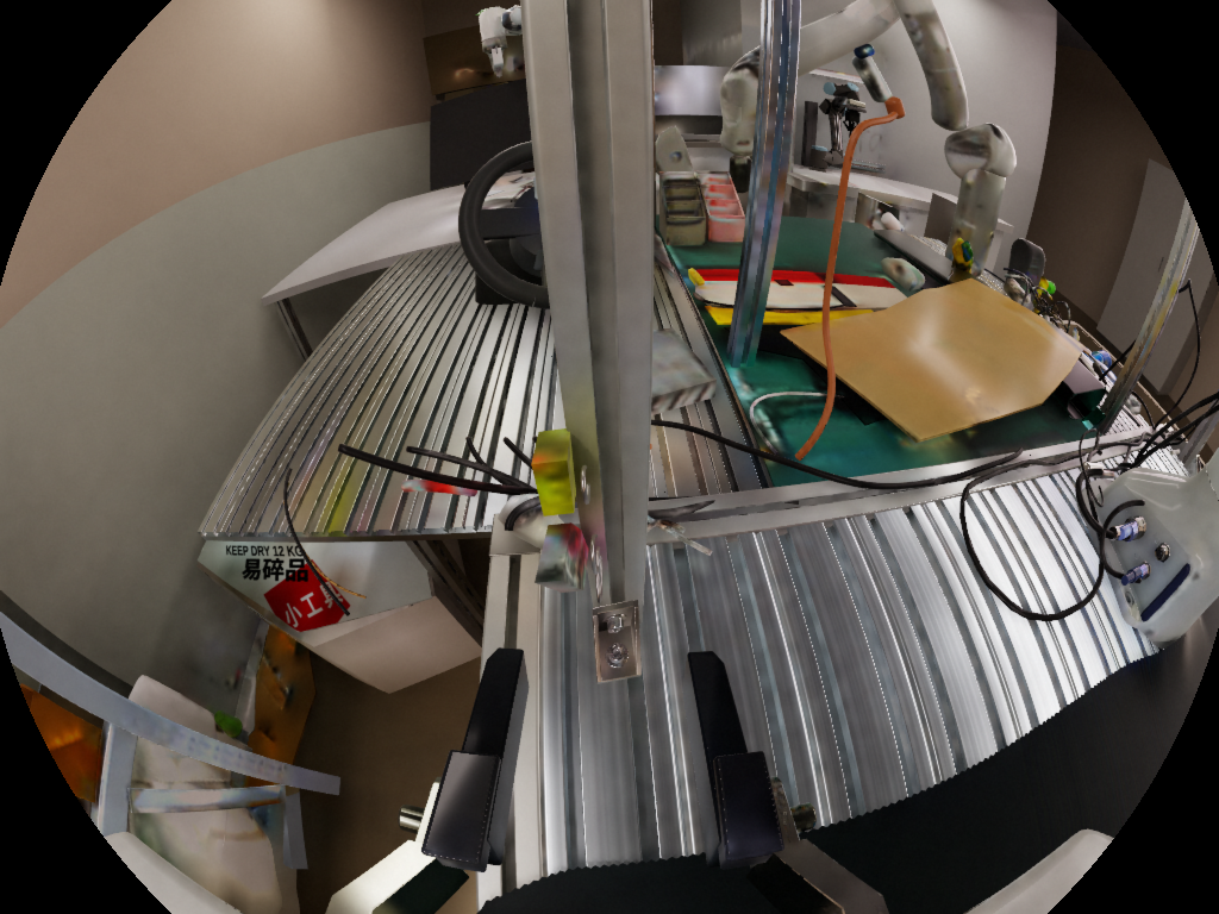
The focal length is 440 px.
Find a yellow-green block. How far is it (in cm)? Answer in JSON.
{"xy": [557, 500], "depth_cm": 15.4}
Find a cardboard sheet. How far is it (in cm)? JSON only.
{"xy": [999, 357], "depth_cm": 45.4}
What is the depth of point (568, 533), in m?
0.173
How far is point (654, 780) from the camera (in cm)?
19.6
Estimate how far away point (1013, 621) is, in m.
0.217
